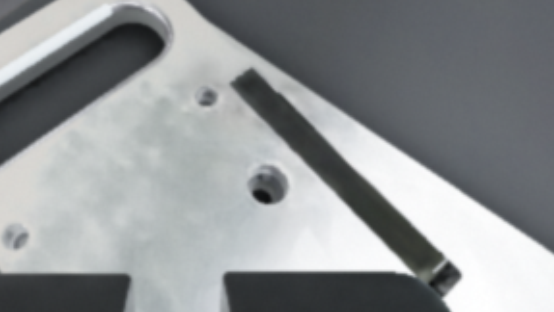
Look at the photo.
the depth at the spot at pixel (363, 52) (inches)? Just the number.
9.1
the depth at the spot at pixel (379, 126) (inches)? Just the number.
8.7
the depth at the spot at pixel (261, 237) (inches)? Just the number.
6.9
